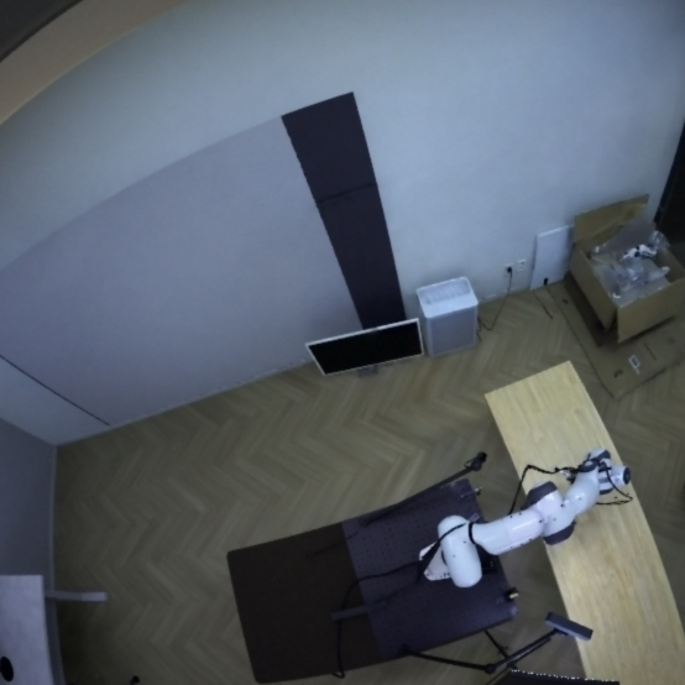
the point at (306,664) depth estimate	1.39m.
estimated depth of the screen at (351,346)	2.60m.
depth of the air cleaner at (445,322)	2.54m.
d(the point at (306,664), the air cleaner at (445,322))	2.08m.
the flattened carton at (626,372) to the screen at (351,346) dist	1.98m.
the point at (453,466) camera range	2.45m.
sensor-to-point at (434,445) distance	2.56m.
